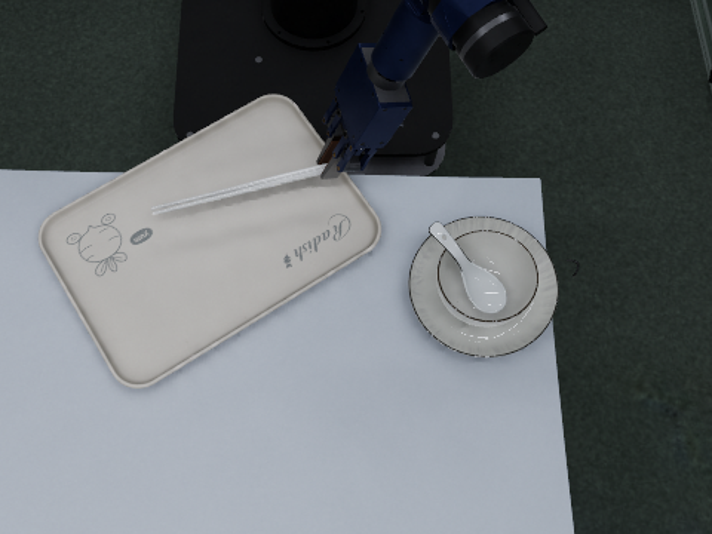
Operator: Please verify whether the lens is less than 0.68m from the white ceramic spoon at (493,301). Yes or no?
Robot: No
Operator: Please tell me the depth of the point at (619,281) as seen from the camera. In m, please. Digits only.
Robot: 1.80
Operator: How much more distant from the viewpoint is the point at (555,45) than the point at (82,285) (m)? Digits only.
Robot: 0.95
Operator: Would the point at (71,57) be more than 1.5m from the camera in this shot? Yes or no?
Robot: Yes
